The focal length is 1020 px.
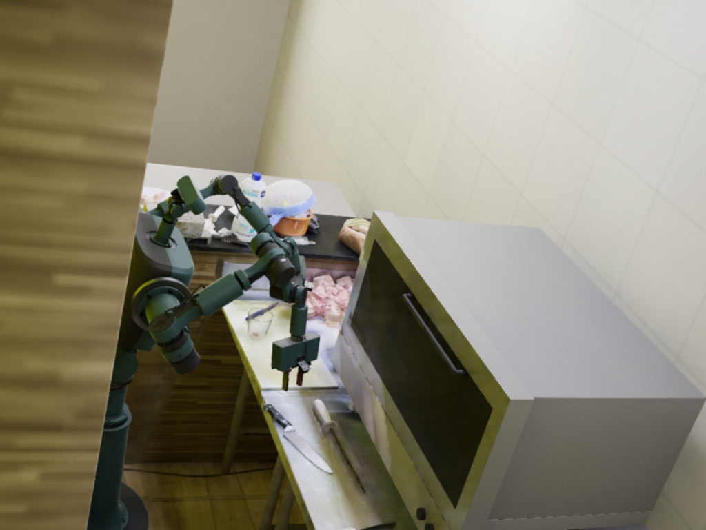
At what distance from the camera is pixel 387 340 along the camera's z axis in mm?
2815

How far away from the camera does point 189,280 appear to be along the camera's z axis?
2.801 metres

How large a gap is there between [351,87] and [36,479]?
3.530 metres

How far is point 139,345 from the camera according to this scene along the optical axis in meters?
2.888

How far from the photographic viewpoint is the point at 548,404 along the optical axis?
228.5 centimetres

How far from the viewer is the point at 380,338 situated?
2.857m

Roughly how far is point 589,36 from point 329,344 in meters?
1.322

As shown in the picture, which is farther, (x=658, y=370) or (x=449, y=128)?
(x=449, y=128)

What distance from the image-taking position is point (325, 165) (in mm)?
5276

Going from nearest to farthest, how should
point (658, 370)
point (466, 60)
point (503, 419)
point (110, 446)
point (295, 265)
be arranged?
point (503, 419), point (658, 370), point (110, 446), point (295, 265), point (466, 60)

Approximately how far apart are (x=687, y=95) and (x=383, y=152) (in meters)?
2.028

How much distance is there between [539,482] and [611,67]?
1278 mm

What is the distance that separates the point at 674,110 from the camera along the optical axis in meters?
2.720

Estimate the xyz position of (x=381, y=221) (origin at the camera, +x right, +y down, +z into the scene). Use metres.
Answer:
(0.081, -0.122, 2.891)

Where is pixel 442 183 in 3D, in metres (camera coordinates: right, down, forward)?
(0.348, -0.316, 3.992)

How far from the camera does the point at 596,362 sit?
97.37 inches

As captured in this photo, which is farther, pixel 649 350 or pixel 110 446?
pixel 110 446
